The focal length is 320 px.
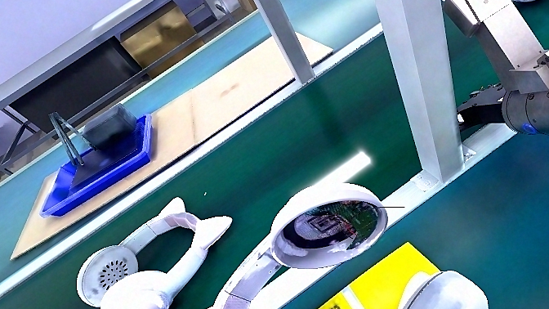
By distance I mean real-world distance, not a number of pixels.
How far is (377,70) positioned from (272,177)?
1.032ft

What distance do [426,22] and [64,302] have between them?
750mm

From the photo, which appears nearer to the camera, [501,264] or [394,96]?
[501,264]

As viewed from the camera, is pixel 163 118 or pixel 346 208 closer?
pixel 346 208

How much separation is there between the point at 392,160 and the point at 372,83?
0.218 meters

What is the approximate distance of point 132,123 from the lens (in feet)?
2.964

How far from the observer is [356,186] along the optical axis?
23.4 cm

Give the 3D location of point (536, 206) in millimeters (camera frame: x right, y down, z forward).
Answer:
(298, 58, 331)

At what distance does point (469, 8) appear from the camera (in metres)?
0.302

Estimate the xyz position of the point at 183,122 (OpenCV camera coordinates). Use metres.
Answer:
(-0.235, -0.085, 0.906)

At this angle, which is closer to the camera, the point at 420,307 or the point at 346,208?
the point at 420,307

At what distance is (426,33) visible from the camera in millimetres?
285

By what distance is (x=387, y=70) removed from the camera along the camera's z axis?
0.644 m

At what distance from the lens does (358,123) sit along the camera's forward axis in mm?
579

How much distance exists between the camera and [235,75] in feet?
3.127

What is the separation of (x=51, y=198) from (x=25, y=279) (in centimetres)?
20.8

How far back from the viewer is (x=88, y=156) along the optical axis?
36.49 inches
